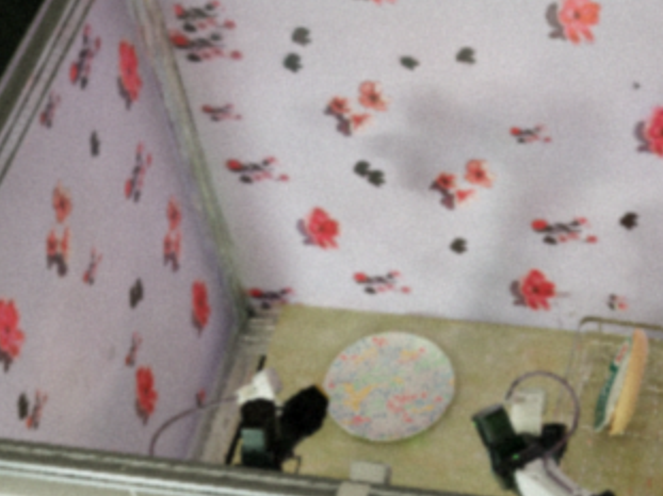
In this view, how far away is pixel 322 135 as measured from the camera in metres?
2.715

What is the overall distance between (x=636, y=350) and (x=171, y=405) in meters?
0.858

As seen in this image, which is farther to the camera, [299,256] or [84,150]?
[299,256]

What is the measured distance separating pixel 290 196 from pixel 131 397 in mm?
482

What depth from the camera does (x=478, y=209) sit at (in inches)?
108.89

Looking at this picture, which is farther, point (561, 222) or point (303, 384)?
point (303, 384)

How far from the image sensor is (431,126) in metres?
2.636

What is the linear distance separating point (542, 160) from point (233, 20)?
0.579 meters

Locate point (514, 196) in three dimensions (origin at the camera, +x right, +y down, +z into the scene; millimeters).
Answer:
(325, -91, 2718)

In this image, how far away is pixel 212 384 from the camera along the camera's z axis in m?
3.052

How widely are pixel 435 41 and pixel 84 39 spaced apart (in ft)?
1.838

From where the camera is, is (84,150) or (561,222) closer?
(84,150)

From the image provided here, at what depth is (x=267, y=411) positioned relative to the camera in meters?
2.344

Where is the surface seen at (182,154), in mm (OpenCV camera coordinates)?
(-268, -169, 2774)

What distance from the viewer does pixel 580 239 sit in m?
2.759

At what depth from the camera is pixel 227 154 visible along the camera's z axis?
281.3 centimetres

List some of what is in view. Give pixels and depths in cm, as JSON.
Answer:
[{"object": "yellow plate", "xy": [625, 401], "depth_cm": 263.5}, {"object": "large speckled plate", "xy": [376, 405], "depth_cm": 290.1}]

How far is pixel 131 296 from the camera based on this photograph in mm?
2637
